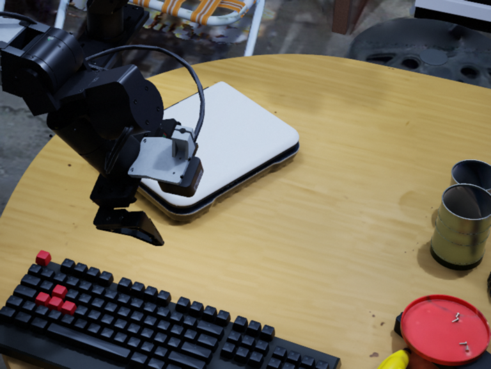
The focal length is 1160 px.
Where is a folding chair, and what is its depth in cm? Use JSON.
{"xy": [204, 9], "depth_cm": 287.1}
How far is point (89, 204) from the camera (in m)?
1.743
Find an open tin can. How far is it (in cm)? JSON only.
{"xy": [448, 237], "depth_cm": 165.1}
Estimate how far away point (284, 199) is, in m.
1.775
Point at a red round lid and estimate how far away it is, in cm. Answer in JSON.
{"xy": [438, 335], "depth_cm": 154.8}
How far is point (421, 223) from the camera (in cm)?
175.2
